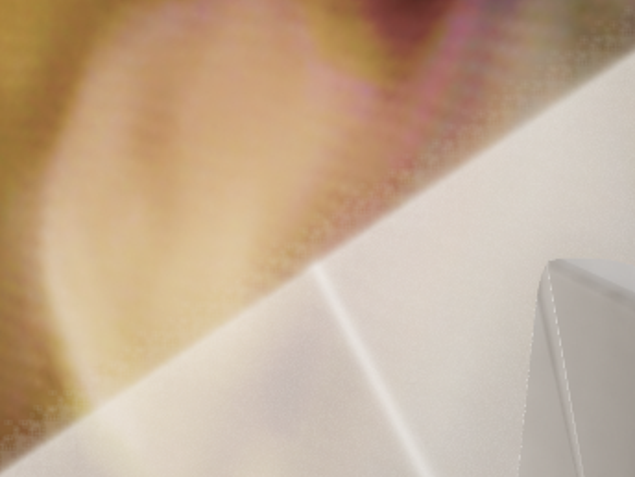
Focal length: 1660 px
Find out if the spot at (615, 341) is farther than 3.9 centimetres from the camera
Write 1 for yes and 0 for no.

1

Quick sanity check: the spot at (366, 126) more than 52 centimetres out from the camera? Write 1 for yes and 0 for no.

0

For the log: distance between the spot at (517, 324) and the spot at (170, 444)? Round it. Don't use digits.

Five centimetres.

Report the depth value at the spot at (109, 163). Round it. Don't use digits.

Twenty-three centimetres.

